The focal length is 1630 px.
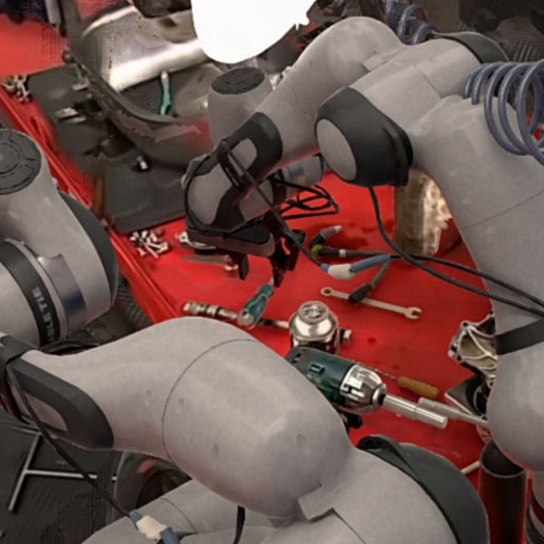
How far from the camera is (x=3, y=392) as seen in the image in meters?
1.27

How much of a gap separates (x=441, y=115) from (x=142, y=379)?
0.52 m

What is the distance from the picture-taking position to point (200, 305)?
2326 mm

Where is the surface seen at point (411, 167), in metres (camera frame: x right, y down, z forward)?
(0.139, -0.104, 1.624)

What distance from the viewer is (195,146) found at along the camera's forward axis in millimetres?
2604

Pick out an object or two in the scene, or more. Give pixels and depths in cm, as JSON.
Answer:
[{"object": "green handled screwdriver", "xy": [257, 303], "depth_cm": 229.0}]

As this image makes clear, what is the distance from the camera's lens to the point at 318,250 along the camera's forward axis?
2.42 meters

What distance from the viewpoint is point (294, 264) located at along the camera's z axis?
87.58 inches

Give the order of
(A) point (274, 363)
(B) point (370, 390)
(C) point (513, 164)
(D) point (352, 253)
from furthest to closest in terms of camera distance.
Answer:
(D) point (352, 253) > (B) point (370, 390) > (C) point (513, 164) > (A) point (274, 363)

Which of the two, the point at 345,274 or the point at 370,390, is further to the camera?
the point at 370,390

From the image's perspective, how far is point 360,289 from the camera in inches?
92.08

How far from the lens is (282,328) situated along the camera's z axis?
2296 millimetres

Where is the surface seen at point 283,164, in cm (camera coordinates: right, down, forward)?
(1.4, -12.2, 185.3)

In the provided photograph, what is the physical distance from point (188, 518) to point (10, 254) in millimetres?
278

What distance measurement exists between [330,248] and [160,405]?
1266 mm

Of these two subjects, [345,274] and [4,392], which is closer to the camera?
[4,392]

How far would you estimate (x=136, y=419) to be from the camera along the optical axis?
3.929 ft

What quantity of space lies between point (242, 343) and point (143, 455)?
1191 mm
